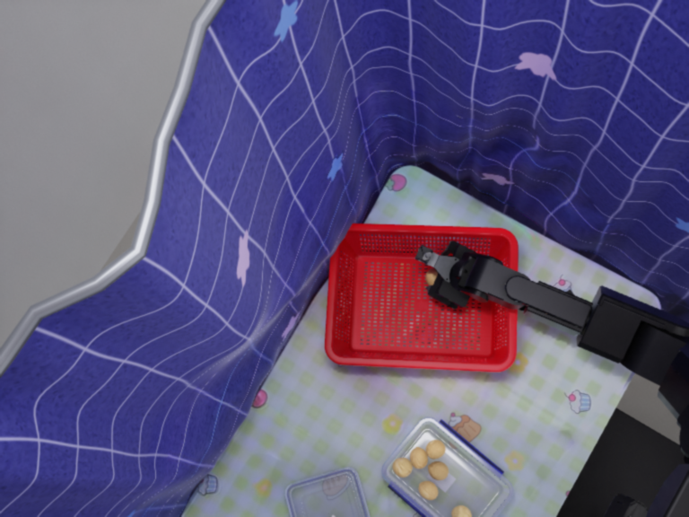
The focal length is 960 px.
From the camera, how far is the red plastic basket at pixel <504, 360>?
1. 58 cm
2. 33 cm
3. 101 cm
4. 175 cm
4
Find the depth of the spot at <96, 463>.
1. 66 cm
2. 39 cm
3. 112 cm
3
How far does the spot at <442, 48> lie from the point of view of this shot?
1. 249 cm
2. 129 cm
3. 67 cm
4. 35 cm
2
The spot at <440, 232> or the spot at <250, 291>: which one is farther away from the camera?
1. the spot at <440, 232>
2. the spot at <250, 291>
1
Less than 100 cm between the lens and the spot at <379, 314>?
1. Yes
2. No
2
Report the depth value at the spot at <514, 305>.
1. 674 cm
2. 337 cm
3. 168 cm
3
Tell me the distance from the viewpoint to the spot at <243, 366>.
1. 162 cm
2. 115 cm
1
